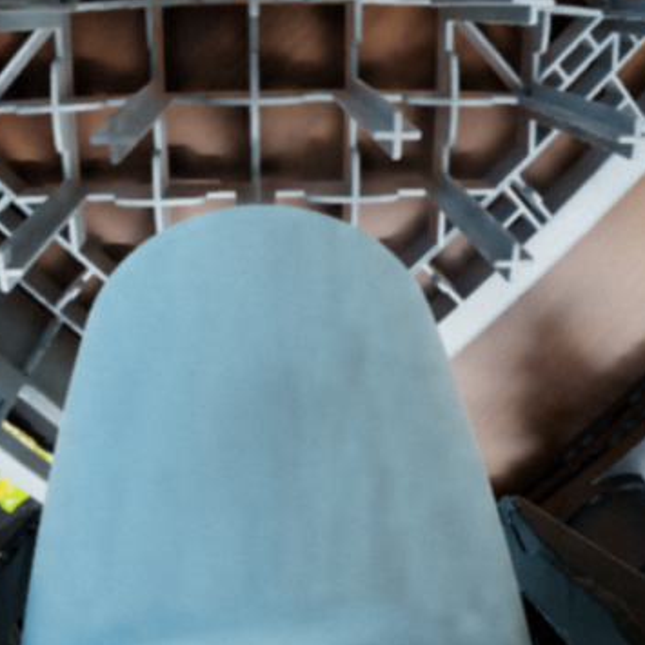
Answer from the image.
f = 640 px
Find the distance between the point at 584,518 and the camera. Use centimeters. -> approximately 30.5cm
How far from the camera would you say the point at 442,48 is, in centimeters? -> approximately 23.0cm
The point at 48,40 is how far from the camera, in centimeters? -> approximately 22.3cm
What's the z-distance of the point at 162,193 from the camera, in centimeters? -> approximately 23.5cm
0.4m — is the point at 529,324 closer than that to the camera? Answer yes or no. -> yes
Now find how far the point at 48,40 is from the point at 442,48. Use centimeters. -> approximately 15.8cm
